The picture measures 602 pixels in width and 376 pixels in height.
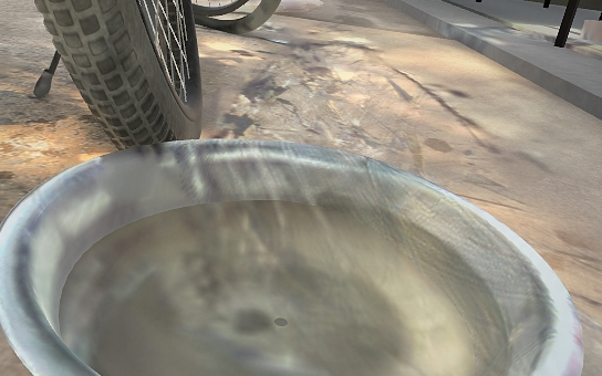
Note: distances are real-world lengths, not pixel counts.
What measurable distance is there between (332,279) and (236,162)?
5.83 inches

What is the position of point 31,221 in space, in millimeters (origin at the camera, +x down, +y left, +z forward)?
(22, 176, 362)

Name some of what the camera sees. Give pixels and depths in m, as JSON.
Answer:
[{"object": "black bicycle", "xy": [141, 93], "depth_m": 0.460}]

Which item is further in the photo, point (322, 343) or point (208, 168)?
point (208, 168)

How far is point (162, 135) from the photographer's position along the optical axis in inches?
20.55

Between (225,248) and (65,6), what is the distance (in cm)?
23.4

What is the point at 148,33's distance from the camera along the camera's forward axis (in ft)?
1.54

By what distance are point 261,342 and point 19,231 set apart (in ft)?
0.58

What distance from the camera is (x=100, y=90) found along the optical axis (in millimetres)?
435

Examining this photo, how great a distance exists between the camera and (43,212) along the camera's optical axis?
1.242 feet

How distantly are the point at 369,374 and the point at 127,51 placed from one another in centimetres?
29.7

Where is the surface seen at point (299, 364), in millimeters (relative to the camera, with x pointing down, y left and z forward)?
(120, 1, 382)

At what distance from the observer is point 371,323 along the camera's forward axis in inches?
17.13

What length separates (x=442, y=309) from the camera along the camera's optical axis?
1.485 ft

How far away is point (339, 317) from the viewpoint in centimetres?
43.6

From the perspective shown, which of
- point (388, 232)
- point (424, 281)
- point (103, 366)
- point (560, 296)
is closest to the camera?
point (103, 366)

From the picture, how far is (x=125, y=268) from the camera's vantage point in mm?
440

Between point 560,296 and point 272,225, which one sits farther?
point 272,225
